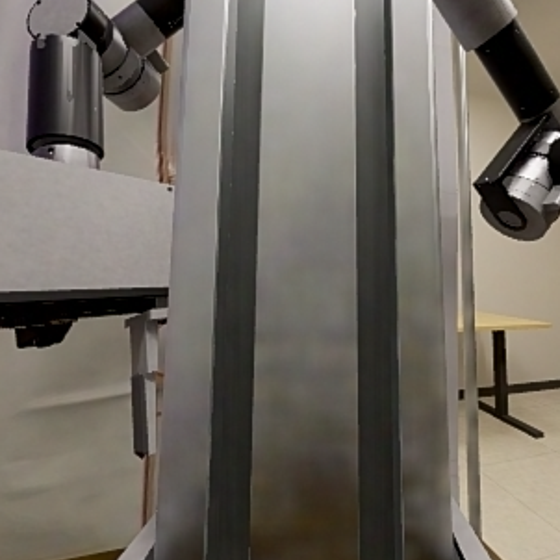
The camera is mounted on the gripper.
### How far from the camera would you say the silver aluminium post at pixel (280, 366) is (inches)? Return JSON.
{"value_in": 3.1}

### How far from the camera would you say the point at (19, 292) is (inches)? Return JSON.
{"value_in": 8.0}

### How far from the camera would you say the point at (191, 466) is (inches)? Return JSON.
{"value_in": 3.2}

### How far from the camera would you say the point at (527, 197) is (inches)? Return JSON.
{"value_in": 14.0}

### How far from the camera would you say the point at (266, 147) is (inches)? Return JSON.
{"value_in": 3.0}

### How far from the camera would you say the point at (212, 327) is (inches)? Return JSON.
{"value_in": 3.2}

